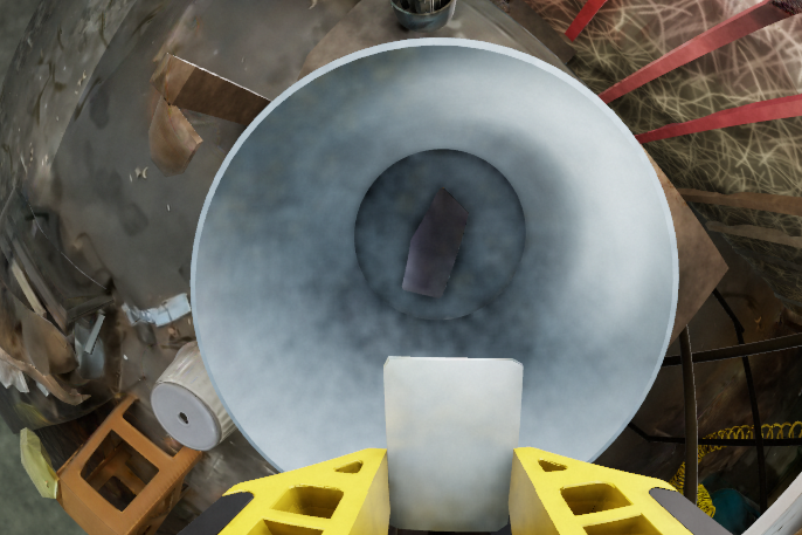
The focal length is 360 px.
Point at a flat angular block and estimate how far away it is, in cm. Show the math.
Pixel: (448, 233)
Edge pixels: (418, 293), (451, 195)
Span in pixels = √((451 − 418)² + (293 − 195)²) = 103 px
Physical span ≈ 10.1 cm
Distance from the camera = focal length × physical span / span in pixels = 360 × 10.1 / 103 = 35.3 cm
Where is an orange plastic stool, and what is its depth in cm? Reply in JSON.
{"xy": [129, 529], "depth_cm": 53.0}
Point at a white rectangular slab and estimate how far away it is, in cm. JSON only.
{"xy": [463, 440], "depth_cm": 7.4}
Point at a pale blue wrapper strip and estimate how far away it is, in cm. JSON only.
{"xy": [172, 307], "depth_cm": 77.4}
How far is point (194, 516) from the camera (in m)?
1.017
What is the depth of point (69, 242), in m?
0.722
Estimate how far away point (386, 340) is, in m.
0.314
